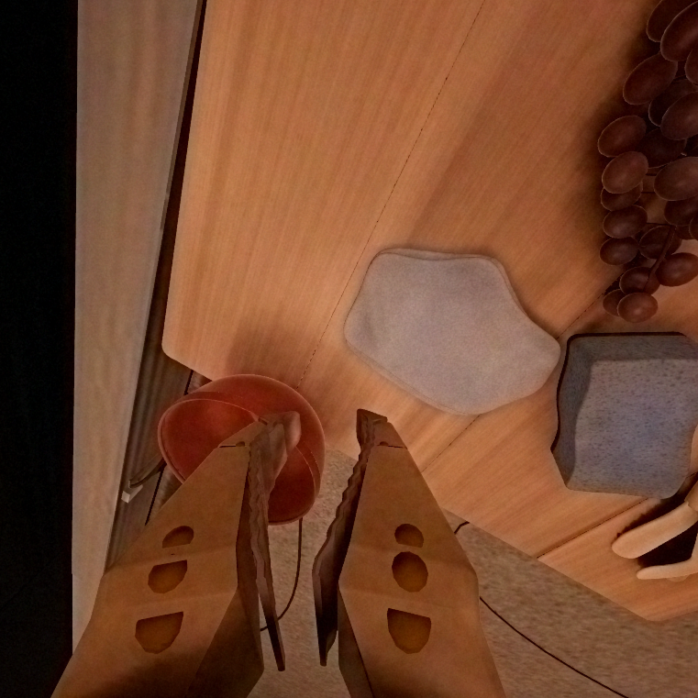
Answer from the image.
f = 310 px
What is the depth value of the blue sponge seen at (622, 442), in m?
About 0.198m.

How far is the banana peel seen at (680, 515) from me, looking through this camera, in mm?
About 242mm.

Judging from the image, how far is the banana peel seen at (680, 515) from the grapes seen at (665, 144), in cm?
About 27.3cm.

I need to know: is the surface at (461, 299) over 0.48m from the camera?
No.

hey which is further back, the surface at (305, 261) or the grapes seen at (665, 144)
The surface at (305, 261).

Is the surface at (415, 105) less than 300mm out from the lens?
Yes.

